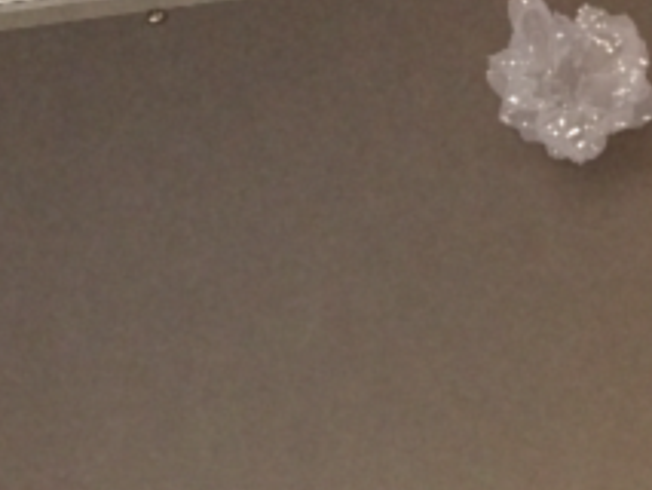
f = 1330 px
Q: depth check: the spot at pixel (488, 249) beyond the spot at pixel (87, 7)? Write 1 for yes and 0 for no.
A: 0
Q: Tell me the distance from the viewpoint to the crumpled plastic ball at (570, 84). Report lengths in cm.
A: 47.3 cm
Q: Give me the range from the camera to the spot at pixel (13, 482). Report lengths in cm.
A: 45.2 cm
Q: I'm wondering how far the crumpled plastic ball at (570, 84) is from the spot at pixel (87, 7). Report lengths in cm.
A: 25.9 cm
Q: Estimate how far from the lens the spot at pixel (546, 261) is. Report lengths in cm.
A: 47.6 cm
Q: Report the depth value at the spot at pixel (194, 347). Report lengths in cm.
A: 47.8 cm
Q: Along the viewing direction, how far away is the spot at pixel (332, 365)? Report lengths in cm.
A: 46.1 cm
